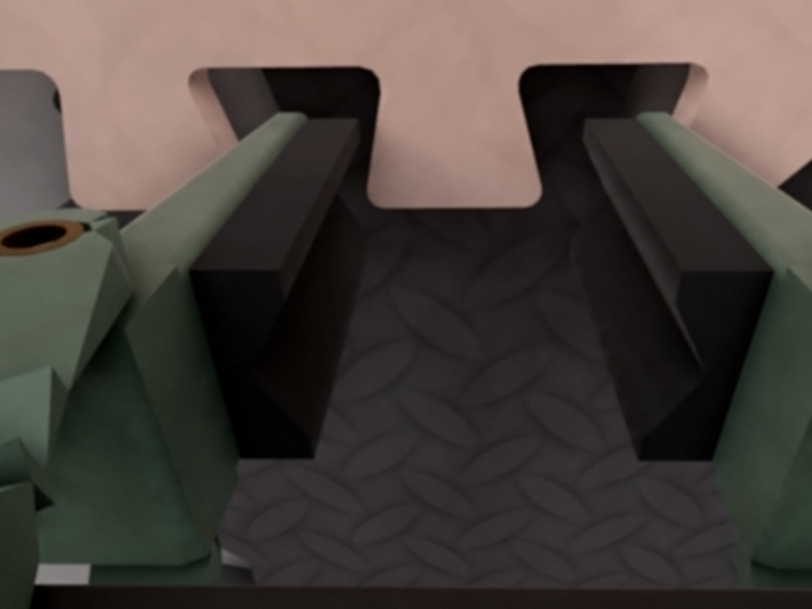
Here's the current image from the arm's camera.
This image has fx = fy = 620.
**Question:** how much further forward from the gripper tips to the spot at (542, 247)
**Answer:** For the fingertips to be even with the spot at (542, 247), the arm must advance 3.8 cm.

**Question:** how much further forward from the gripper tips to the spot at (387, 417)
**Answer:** For the fingertips to be even with the spot at (387, 417), the arm must advance 4.0 cm.

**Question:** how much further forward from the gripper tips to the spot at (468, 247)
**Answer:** For the fingertips to be even with the spot at (468, 247), the arm must advance 3.8 cm.

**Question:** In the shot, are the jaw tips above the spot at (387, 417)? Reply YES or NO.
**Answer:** YES.

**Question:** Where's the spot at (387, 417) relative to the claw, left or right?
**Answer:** Relative to the end effector, the spot at (387, 417) falls on the left.

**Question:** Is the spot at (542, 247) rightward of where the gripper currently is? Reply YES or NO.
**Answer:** YES.

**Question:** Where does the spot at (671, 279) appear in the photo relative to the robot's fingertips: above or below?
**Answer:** In the photo, the spot at (671, 279) is below the robot's fingertips.

